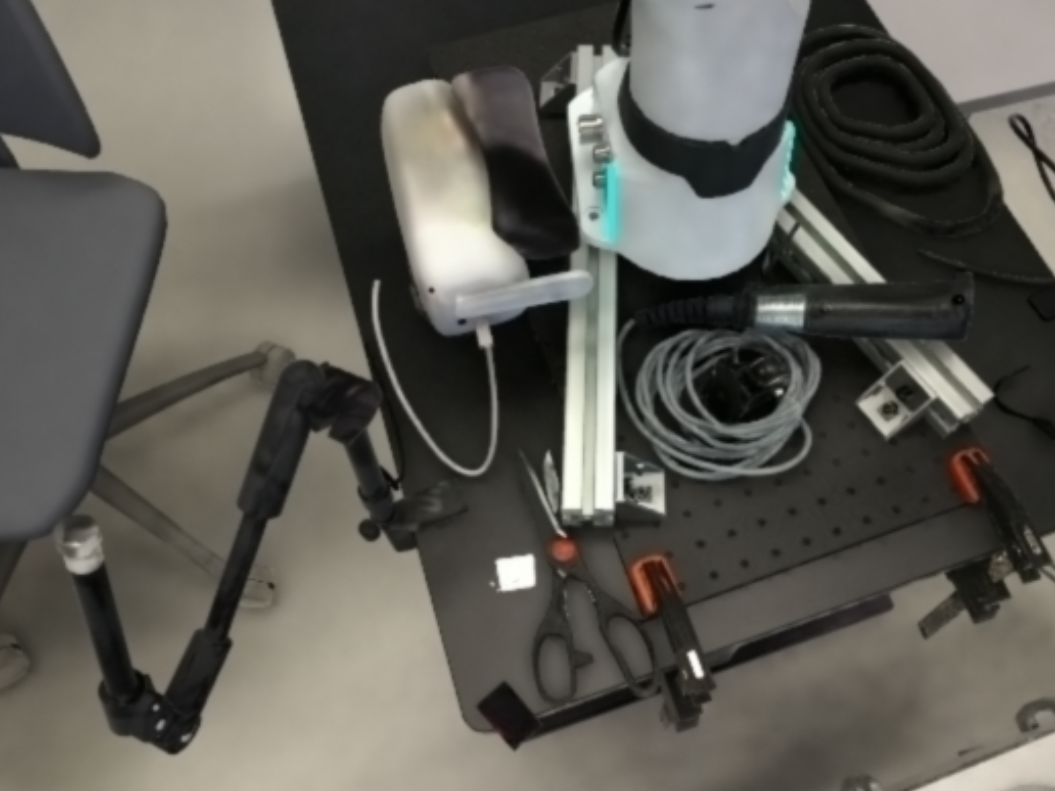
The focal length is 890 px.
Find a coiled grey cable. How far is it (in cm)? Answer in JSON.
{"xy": [798, 348], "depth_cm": 70.6}
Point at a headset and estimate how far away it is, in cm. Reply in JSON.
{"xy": [514, 236], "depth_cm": 59.7}
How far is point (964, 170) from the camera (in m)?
0.82
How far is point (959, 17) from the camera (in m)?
1.01
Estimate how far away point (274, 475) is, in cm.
46.3
